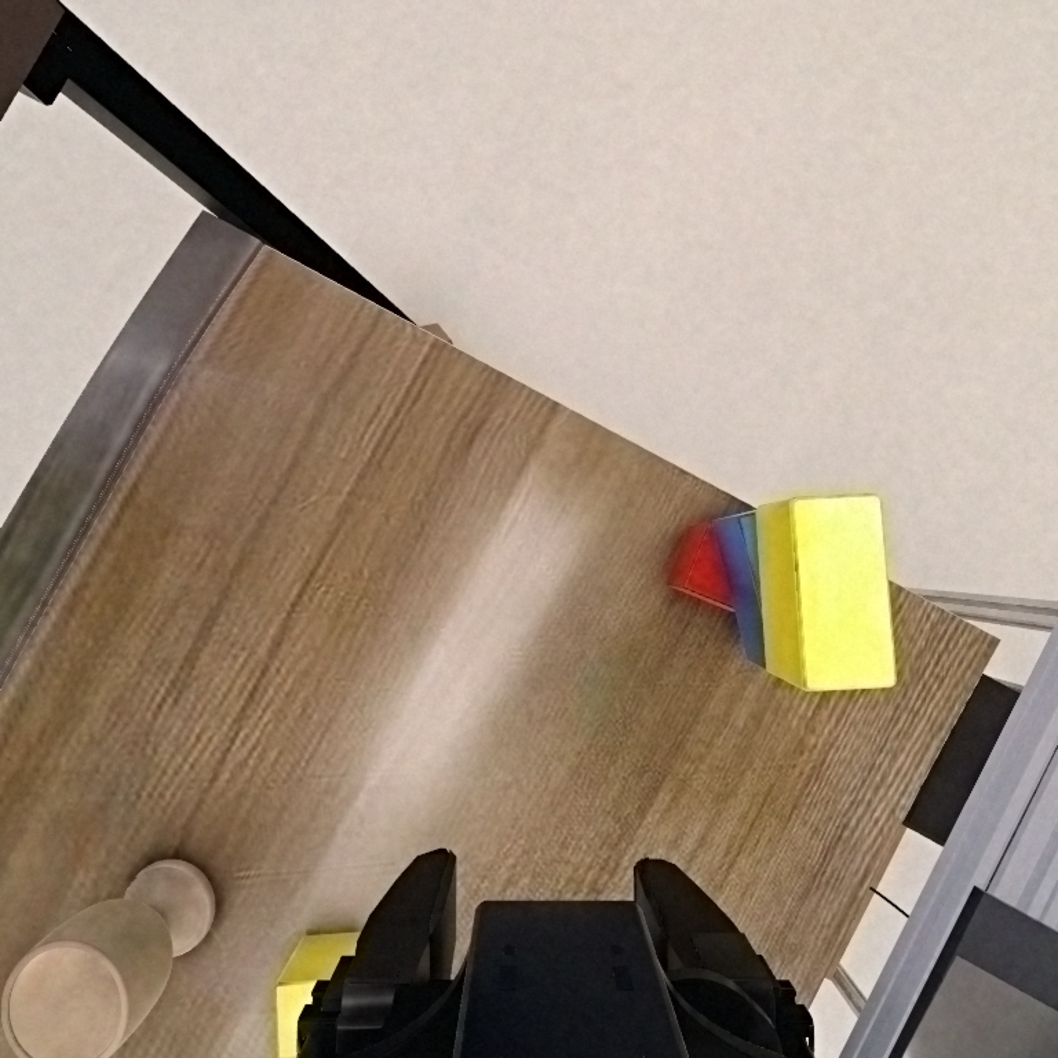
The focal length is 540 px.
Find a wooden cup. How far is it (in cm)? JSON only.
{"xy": [59, 1009], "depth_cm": 20.8}
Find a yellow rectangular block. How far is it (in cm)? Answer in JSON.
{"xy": [823, 540], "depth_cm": 16.9}
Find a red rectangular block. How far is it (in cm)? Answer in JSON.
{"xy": [703, 558], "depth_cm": 22.7}
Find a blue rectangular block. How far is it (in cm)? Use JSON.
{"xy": [747, 605], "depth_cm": 20.9}
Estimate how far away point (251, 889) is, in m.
0.25
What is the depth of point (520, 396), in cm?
26.2
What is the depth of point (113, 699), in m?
0.26
